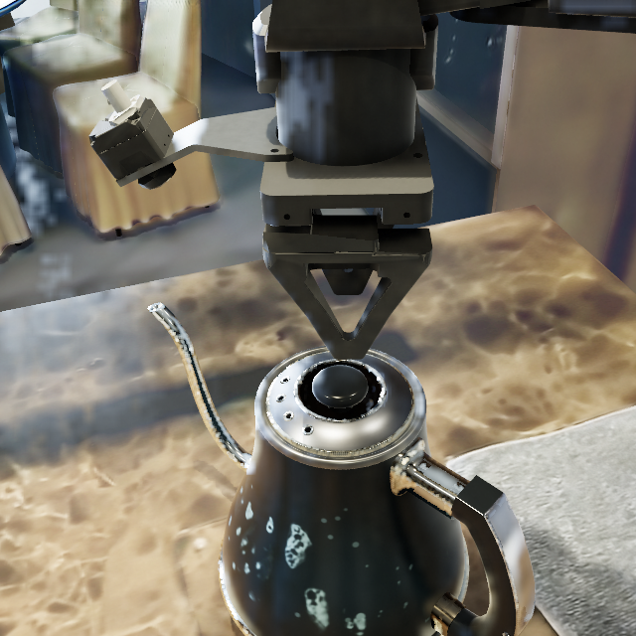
distance camera the black kettle at x=351, y=545
Measure in millimeters.
Answer: 398 mm
how far away is the spot at x=511, y=349 from the camera in this shot
Measure in millimeters.
Answer: 694 mm
Could you check which is nearer to the camera, the silver kettle lid at x=337, y=422 or the spot at x=506, y=330?
Answer: The silver kettle lid at x=337, y=422
The spot at x=614, y=360 and the spot at x=280, y=242: which is further from the camera?
Answer: The spot at x=614, y=360
